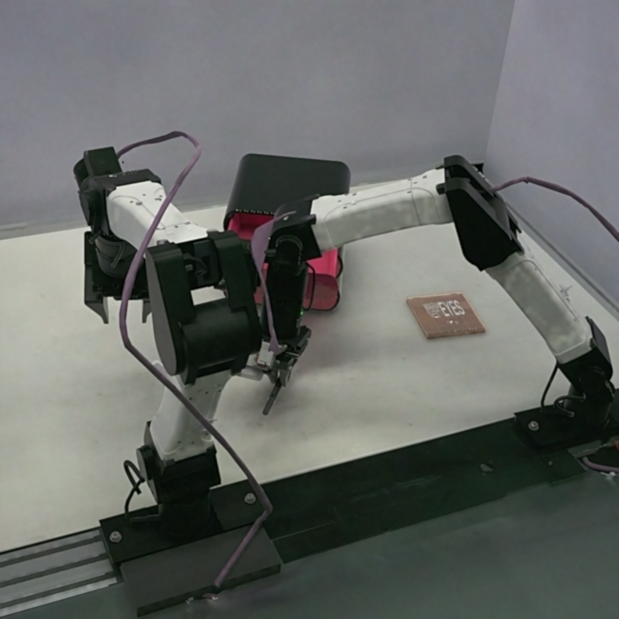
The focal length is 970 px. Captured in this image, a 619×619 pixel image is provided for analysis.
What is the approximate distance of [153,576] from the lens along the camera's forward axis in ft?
3.766

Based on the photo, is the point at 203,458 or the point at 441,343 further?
the point at 441,343

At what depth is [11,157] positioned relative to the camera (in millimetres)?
1693

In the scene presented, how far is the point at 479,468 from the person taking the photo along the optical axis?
1354 millimetres

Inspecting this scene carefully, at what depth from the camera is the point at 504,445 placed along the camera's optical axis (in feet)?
4.575

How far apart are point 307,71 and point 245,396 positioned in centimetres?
69.4

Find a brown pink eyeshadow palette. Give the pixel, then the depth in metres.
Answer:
(457,319), 1.612 metres

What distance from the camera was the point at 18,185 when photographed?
5.670ft

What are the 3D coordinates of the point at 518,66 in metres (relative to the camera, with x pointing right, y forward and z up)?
(0.419, 1.934, 0.486)

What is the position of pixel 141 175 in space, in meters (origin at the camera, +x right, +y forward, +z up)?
(-0.191, 1.102, 0.153)

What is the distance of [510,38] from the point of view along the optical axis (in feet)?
6.375

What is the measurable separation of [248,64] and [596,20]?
0.621m

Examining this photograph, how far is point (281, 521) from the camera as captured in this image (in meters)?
1.254

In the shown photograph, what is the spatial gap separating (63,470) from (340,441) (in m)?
0.385

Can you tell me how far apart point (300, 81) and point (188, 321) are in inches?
39.86

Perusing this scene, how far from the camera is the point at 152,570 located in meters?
1.155

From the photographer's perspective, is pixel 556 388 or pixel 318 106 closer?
pixel 556 388

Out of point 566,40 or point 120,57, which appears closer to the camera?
point 120,57
